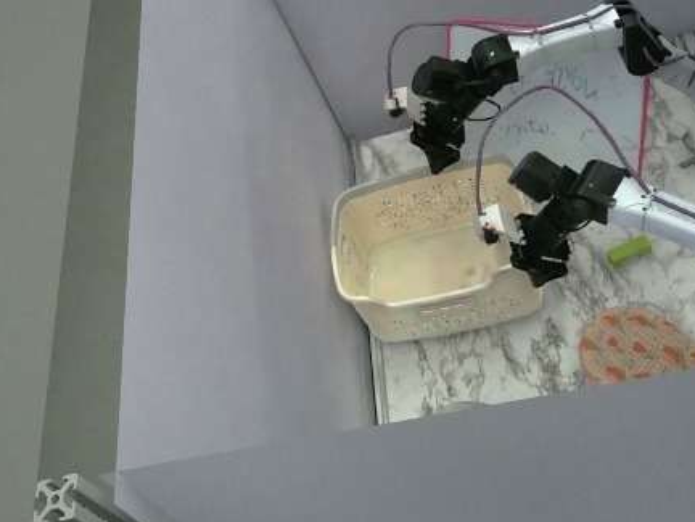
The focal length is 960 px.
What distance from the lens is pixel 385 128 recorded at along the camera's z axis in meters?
2.252

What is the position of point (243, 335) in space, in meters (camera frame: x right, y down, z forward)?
(-0.137, 0.098, 1.266)

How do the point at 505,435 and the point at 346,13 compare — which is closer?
the point at 505,435

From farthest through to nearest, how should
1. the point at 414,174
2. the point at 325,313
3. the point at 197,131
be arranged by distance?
the point at 414,174 > the point at 325,313 > the point at 197,131

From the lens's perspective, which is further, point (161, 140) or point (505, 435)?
point (161, 140)

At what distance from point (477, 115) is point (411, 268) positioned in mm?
344

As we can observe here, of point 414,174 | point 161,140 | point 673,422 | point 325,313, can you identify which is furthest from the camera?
point 414,174

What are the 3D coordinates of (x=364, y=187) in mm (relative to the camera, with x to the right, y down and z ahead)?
(33, -143, 1875)

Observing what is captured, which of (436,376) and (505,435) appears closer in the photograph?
(505,435)

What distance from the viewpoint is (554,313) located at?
5.974ft

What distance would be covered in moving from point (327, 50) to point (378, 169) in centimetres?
29.0

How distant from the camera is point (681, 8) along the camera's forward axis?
2.039m

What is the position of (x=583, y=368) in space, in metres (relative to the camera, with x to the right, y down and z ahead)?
(0.409, 0.185, 1.698)

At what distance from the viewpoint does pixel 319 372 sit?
1.590 metres

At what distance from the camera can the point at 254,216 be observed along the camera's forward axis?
56.95 inches

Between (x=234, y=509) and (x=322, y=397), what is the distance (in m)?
0.660

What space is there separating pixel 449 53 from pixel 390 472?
1275 mm

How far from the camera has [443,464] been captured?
848mm

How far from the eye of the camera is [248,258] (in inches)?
53.81

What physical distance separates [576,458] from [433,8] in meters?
1.322

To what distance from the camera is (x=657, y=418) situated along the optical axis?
0.788 metres

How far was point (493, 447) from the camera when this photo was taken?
82.2cm

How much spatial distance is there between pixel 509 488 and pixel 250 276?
570mm
